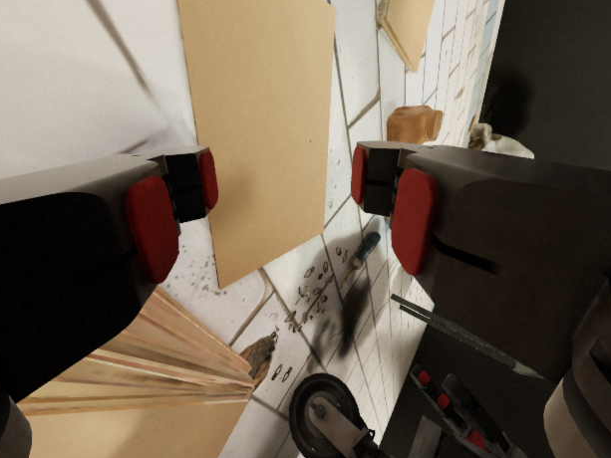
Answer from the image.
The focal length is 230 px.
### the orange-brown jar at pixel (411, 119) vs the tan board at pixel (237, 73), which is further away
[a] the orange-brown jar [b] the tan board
[a] the orange-brown jar

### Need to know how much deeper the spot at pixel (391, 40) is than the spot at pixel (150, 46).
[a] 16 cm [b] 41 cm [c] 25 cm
[c] 25 cm

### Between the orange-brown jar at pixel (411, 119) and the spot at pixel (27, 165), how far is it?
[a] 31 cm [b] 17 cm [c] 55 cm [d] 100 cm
[c] 55 cm

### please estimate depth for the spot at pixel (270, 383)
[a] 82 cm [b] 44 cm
[b] 44 cm

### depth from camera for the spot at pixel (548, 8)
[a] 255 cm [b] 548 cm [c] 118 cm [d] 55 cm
[c] 118 cm

